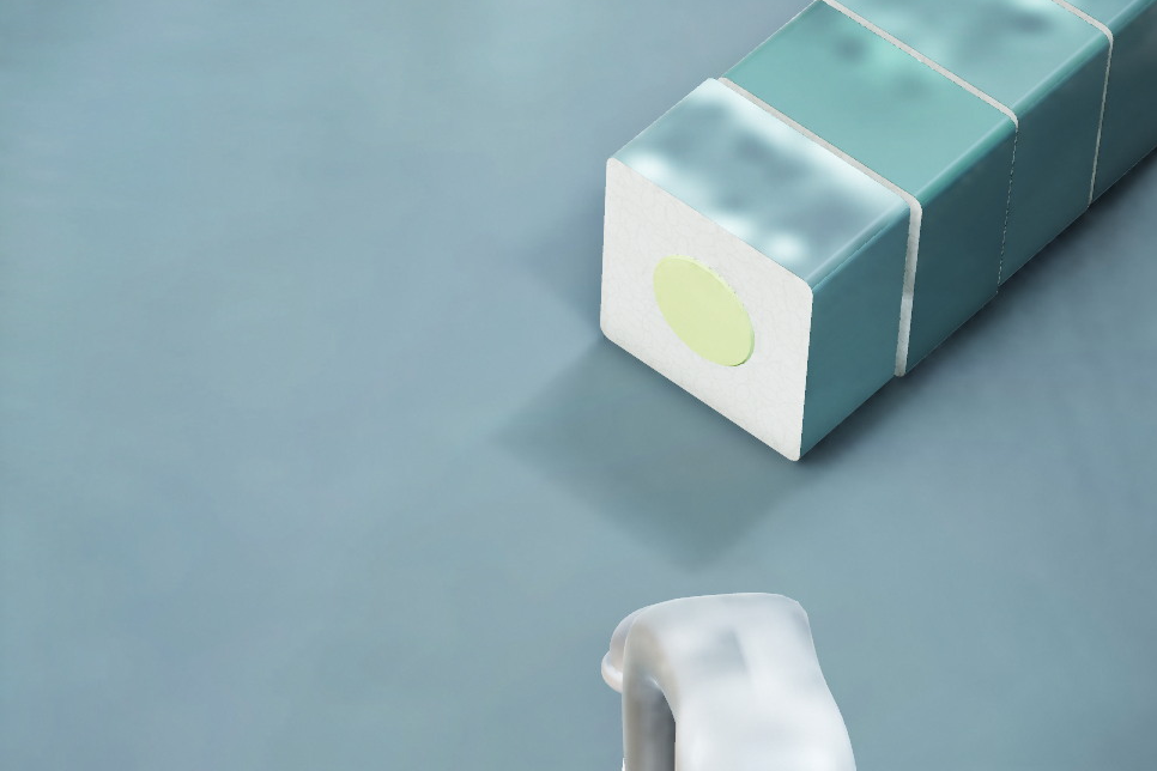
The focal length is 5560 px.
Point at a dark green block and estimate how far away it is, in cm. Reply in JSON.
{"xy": [757, 289], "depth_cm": 75.4}
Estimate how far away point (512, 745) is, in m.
0.736
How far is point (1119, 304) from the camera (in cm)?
79.5
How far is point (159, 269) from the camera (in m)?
0.791
